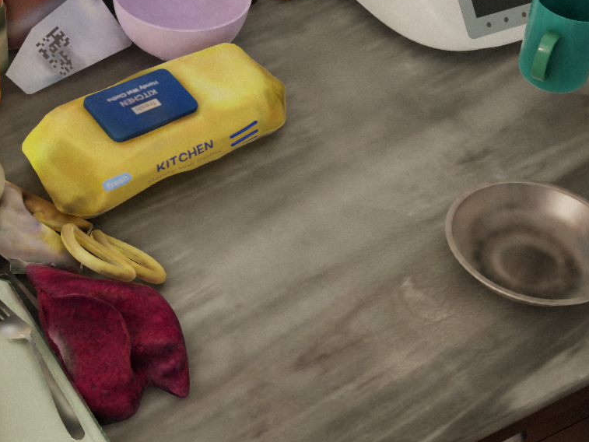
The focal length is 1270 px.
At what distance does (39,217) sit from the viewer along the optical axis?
1151mm

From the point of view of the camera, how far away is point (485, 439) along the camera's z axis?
1.142 metres

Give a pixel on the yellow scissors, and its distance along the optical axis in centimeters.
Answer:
[108, 247], 112.2 centimeters

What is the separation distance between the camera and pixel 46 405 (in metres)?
0.980

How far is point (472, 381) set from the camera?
108.3cm

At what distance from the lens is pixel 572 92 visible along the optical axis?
1415mm

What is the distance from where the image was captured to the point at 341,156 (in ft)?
4.232

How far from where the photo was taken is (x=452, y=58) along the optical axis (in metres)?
1.440

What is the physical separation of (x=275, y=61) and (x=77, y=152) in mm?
320

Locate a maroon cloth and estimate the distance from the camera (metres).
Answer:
[128, 345], 1.004 metres

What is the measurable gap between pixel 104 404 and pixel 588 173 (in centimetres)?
58.3

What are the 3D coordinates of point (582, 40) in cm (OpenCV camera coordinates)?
(28.9, -18.2, 129.0)

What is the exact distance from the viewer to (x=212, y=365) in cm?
106.4

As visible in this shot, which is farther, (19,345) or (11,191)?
(11,191)

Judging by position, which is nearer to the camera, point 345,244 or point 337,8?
point 345,244

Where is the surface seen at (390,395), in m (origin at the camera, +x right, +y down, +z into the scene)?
(0.081, 0.146, 1.061)

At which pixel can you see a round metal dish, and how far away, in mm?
(566, 239), 1227 mm

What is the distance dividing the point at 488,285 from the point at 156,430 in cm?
32.5

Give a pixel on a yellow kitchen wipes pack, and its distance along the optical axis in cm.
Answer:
(232, 103), 124.9 cm

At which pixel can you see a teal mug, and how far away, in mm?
(566, 62), 1309 mm

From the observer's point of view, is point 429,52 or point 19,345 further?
point 429,52

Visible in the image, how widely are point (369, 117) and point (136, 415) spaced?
0.469 metres
